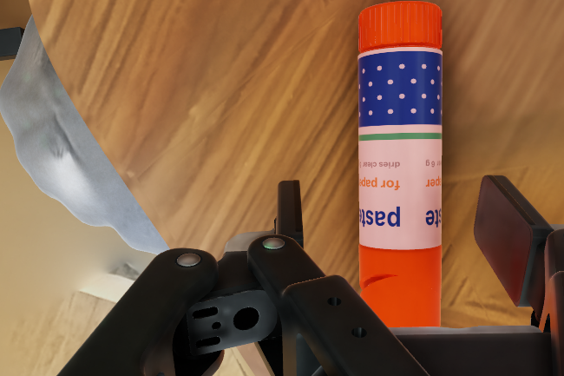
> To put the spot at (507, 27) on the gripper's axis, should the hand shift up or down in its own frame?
up
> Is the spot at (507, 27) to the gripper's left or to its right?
right
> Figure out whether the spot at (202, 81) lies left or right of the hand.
left
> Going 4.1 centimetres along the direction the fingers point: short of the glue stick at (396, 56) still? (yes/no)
no
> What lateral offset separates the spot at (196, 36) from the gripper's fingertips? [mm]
left: 66 millimetres
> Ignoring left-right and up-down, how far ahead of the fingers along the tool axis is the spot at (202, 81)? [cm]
4.3 centimetres
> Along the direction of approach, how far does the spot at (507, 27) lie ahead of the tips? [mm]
47 millimetres
